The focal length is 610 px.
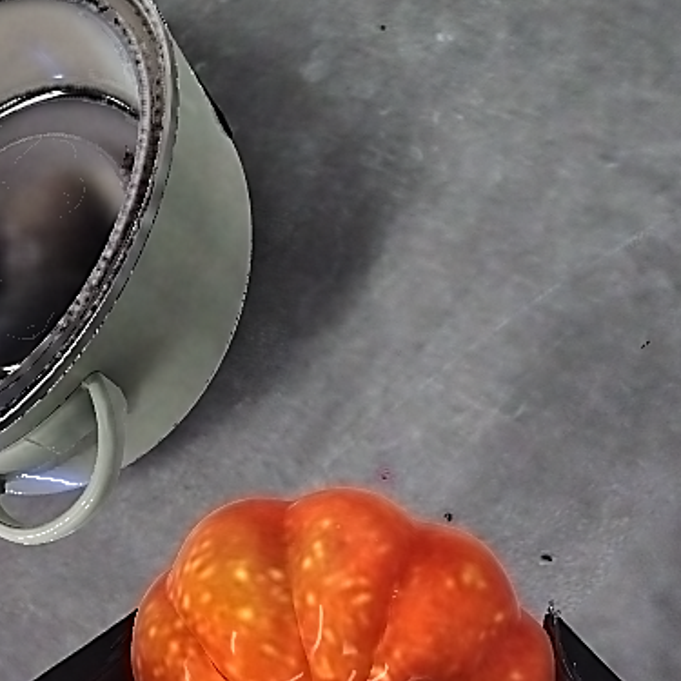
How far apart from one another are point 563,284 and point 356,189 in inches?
4.85

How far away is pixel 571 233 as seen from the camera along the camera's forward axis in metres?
0.306

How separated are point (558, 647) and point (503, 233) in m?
0.245

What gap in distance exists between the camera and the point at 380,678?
0.085 meters

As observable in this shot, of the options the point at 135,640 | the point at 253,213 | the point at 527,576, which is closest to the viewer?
the point at 135,640

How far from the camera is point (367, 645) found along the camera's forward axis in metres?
0.086

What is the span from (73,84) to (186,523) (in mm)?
243

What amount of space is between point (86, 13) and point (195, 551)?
23.7 centimetres

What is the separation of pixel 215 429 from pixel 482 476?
132 millimetres

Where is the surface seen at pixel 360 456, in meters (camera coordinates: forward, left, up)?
(0.292, -0.009, -0.057)

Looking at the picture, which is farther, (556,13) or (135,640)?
(556,13)

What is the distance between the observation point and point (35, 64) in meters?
0.282

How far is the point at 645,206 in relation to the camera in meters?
0.305

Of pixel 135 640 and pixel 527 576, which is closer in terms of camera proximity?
pixel 135 640

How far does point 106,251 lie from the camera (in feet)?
0.624

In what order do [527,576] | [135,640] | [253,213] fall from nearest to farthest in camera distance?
[135,640] → [527,576] → [253,213]

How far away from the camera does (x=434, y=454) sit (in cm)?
28.9

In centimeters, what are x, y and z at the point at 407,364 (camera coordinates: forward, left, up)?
(30.0, -3.3, -1.2)

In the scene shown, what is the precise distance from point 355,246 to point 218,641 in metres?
0.251

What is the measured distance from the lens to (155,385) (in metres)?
0.228

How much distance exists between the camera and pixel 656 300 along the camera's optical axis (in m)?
0.293

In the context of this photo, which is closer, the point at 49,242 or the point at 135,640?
the point at 135,640

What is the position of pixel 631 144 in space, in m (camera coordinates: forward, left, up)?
(0.314, -0.172, 0.111)
